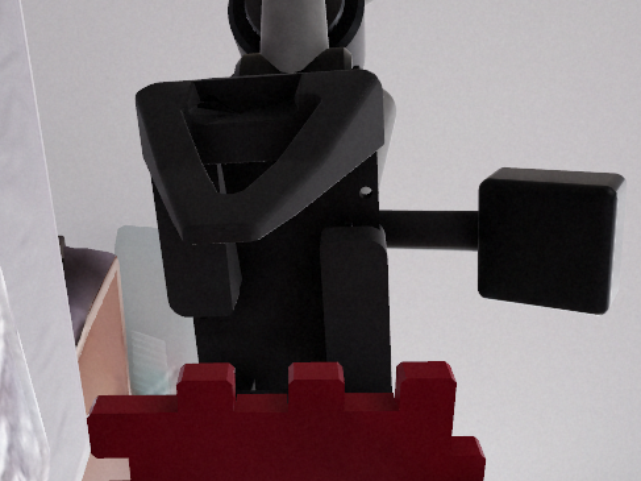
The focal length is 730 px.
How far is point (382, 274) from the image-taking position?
22.0 cm

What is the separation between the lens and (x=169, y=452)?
0.319ft

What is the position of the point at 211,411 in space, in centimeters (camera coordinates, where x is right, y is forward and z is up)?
(-1.4, 9.5, -2.2)

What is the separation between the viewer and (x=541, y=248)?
233mm

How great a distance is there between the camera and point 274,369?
25.6 centimetres

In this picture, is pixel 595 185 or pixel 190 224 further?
pixel 595 185

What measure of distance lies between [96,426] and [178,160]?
0.086 meters

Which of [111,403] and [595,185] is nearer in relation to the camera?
[111,403]

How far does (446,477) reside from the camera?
10.0 centimetres

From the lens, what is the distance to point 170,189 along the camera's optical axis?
157 millimetres

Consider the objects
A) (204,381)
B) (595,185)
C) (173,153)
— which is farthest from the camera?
(595,185)

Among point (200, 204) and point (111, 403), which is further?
point (200, 204)

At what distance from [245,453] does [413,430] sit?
23 mm

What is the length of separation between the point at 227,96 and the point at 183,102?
0.014m

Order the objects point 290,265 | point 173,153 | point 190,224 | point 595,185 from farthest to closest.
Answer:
point 290,265 → point 595,185 → point 173,153 → point 190,224

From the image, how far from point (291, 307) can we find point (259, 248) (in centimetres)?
2.3

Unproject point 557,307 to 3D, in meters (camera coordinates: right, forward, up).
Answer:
(0.075, 0.237, -0.021)

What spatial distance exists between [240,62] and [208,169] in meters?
0.115

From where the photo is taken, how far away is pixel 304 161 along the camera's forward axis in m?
0.164

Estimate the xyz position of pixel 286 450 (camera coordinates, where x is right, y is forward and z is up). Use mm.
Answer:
(-5, 98, -28)

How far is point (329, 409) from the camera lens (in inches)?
3.76

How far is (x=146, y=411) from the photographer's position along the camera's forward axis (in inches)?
3.73

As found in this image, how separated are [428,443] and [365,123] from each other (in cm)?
10.6
